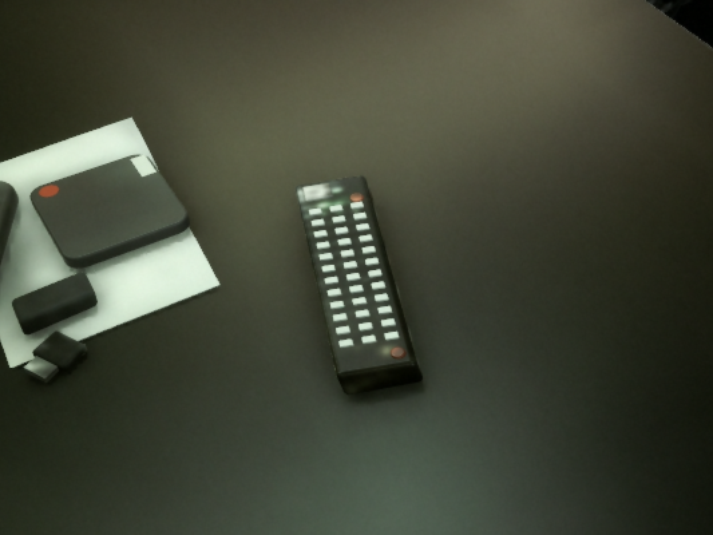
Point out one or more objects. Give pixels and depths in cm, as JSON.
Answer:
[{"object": "black remote control", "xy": [355, 234], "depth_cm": 80.9}, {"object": "small plug", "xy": [62, 352], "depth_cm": 78.3}, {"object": "small black block", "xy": [72, 297], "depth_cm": 80.3}]

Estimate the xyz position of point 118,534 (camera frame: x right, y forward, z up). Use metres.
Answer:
(-0.125, 0.697, -0.140)

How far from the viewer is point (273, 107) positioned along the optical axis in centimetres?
94.1

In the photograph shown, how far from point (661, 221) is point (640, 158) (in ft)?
0.199

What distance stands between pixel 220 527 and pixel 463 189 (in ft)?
0.946

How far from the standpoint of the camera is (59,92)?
97.7cm

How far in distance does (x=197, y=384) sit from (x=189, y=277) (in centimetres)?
8.6

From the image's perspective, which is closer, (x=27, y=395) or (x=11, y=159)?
(x=27, y=395)

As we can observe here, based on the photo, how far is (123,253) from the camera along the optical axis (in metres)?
0.843

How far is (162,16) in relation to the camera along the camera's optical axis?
103.5 centimetres

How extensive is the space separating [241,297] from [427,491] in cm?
18.5

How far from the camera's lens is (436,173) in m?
0.876

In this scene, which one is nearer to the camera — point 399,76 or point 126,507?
point 126,507

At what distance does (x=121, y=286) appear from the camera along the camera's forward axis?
82.5 centimetres

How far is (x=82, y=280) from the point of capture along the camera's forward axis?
2.665ft

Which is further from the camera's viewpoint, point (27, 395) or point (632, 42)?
point (632, 42)

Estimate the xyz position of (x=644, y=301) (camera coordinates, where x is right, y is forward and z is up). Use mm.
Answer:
(169, 779, -20)

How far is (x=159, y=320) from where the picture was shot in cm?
80.4
